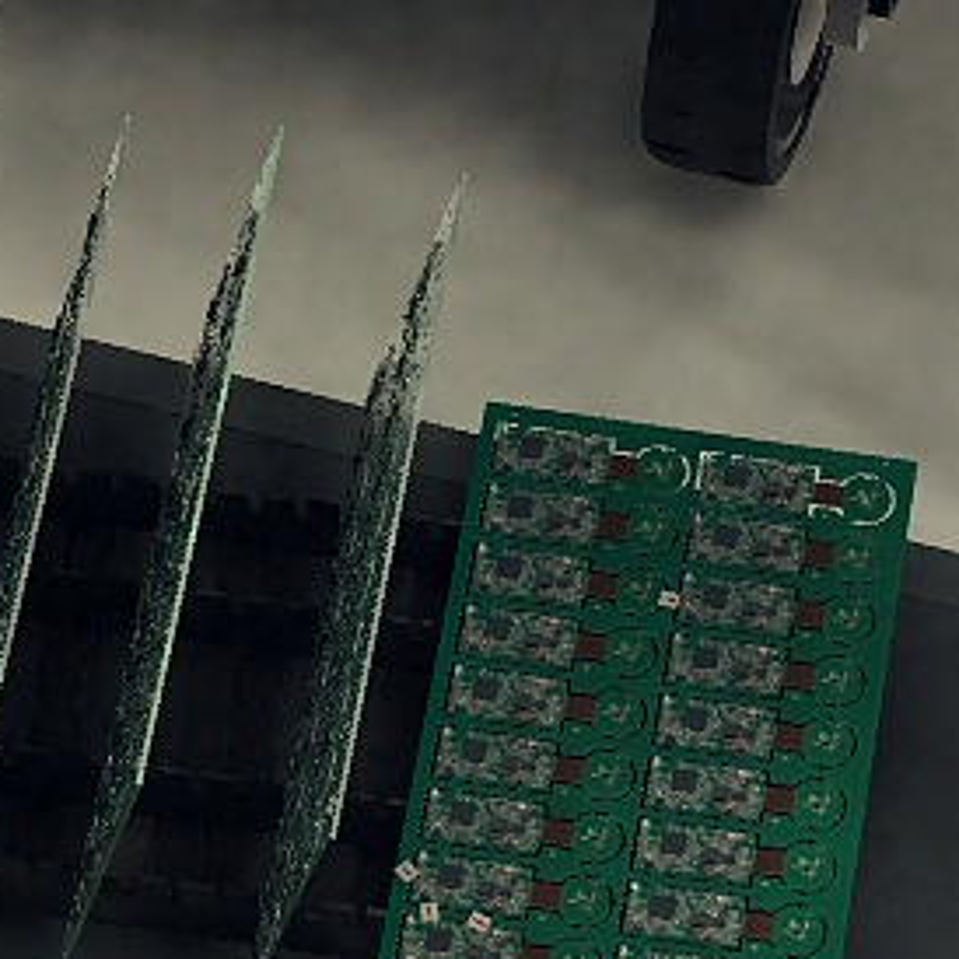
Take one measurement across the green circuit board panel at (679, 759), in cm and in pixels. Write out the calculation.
True size ≈ 13.4 cm
Edges: (424, 720), (867, 789)
Apparent size = √((867 − 424)² + (789 − 720)²) = 448 px
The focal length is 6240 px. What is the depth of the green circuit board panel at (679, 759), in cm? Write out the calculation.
Depth = focal length × true size / apparent size = 6240 × 13.4 / 448 = 186.6 cm
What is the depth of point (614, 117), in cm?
220.5
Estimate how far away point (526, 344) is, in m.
2.160
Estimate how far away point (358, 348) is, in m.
2.159
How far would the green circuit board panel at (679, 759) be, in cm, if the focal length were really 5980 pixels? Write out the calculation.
Depth = focal length × true size / apparent size = 5980 × 13.4 / 448 = 178.9 cm
